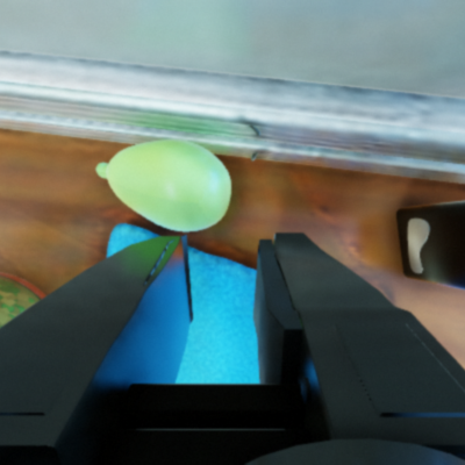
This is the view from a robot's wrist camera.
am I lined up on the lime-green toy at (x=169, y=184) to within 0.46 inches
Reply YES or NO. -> NO
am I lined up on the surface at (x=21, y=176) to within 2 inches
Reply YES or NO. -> NO
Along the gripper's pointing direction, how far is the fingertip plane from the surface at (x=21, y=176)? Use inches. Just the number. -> 2
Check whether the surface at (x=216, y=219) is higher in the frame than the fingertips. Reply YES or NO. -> YES
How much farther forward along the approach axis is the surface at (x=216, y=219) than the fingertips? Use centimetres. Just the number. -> 2
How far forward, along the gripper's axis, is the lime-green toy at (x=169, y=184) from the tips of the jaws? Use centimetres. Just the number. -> 1
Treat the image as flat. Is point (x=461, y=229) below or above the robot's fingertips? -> above
